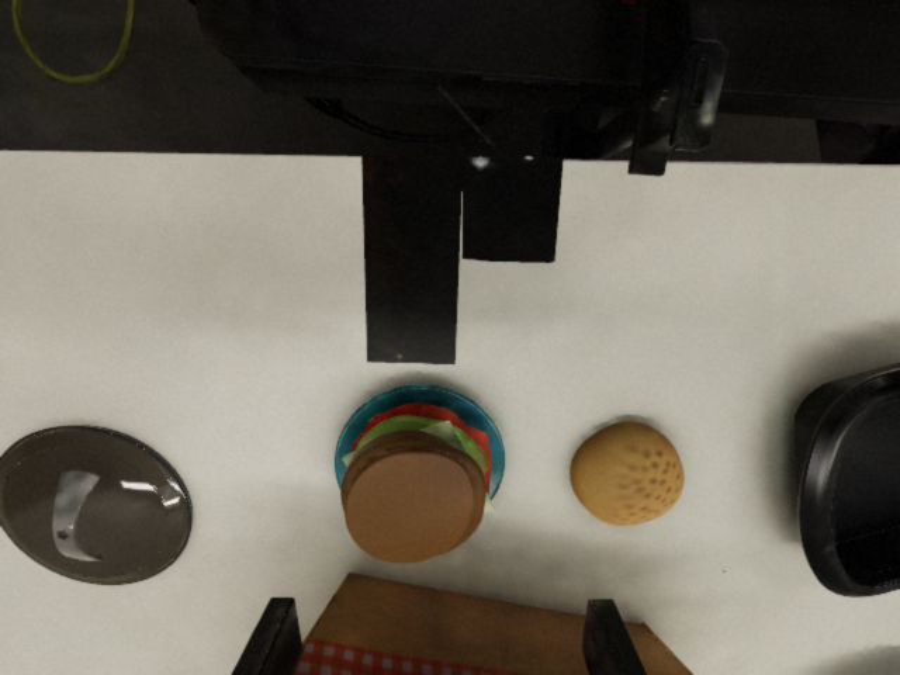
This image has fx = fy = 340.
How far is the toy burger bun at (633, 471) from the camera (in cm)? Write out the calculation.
Real size ≈ 6.3 cm
Opposite edges: (578, 499), (676, 450)
Apparent size = √((676 - 578)² + (499 - 450)²) = 110 px
Depth = focal length × real size / apparent size = 340 × 6.3 / 110 = 19.5 cm
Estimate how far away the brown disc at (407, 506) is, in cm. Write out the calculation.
Real size ≈ 6.2 cm
Opposite edges: (344, 506), (473, 506)
Apparent size = 473 - 344 = 129 px
Depth = focal length × real size / apparent size = 340 × 6.2 / 129 = 16.3 cm
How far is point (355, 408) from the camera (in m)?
0.20
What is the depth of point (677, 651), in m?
0.26
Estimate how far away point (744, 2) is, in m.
0.16
